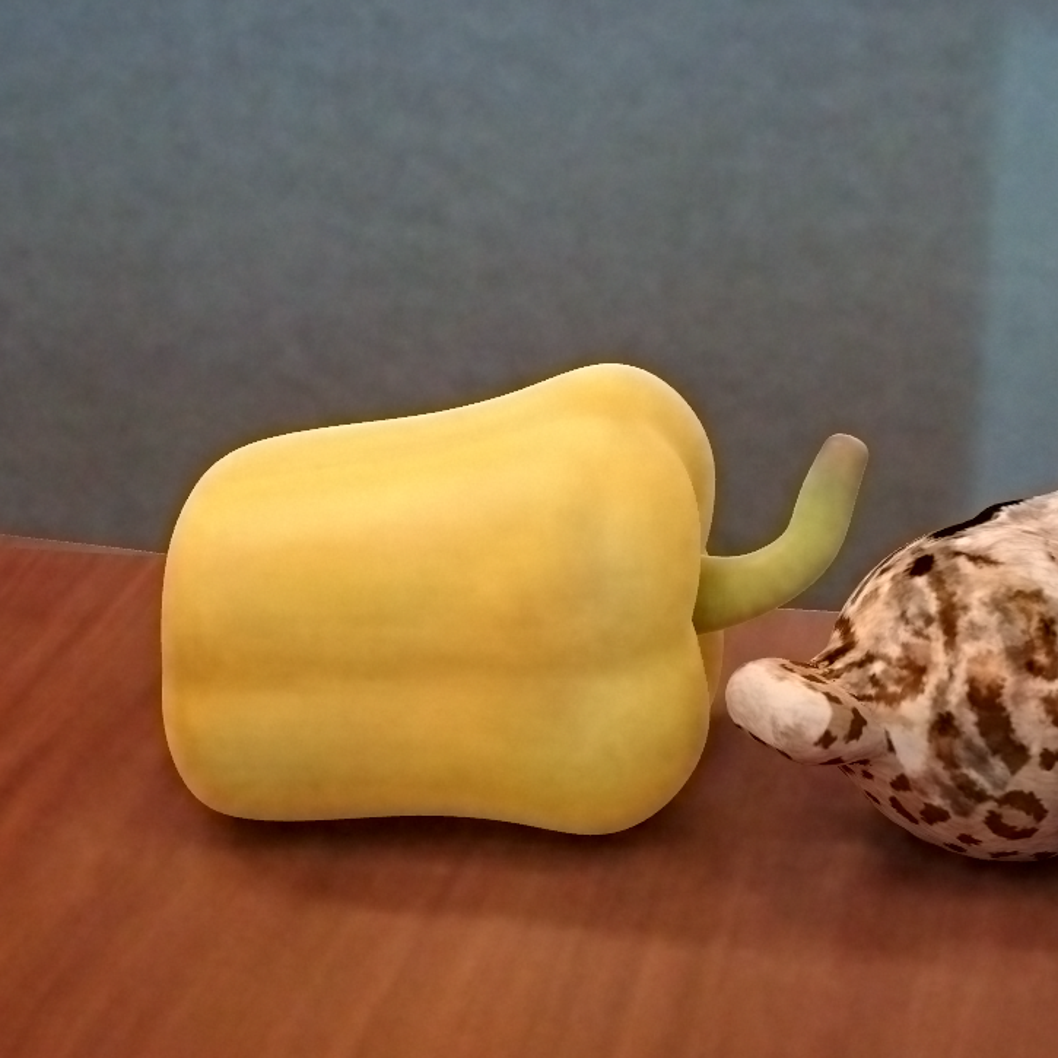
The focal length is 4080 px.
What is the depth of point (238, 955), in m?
0.402
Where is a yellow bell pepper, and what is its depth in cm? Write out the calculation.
Pixel: (578, 612)
Edges: (163, 579), (777, 607)
Size in pixels = √((777 - 163)² + (607 - 579)²) = 615 px
Physical size ≈ 6.3 cm
Distance = focal length · physical size / size in pixels = 4080 · 6.3 / 615 = 41.8 cm
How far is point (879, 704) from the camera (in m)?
0.400
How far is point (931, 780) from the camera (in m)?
0.400
